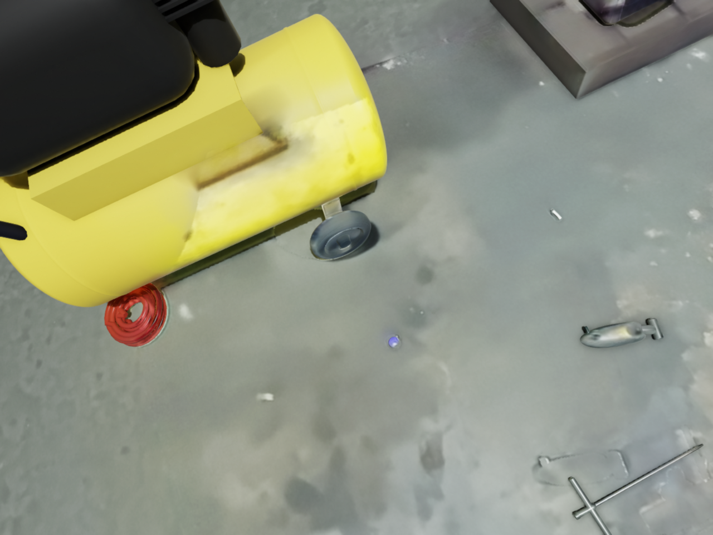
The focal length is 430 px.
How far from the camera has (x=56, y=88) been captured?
16.51 inches

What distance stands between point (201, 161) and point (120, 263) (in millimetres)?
194

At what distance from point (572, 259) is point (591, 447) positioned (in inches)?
11.29

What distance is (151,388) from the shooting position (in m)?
0.811

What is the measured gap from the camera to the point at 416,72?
0.897 meters

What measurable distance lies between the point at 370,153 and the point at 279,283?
1.094ft

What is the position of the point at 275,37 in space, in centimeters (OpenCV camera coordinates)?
(-10.9, -31.0, 58.5)

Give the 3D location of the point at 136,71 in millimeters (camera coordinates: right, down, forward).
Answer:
(-219, -196, 434)

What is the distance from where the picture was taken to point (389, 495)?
66.8 cm

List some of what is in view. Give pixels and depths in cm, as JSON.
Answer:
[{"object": "blue-grey wheel", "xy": [341, 227], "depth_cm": 70.8}]

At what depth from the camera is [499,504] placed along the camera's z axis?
0.632 m

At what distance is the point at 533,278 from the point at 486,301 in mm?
87

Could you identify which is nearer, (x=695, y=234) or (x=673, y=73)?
(x=695, y=234)

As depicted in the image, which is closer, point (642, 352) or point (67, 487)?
point (642, 352)

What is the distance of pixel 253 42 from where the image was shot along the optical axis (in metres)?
1.026

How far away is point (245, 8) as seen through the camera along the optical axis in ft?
3.502

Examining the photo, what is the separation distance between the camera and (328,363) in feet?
2.465

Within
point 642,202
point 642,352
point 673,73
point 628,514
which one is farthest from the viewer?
point 673,73
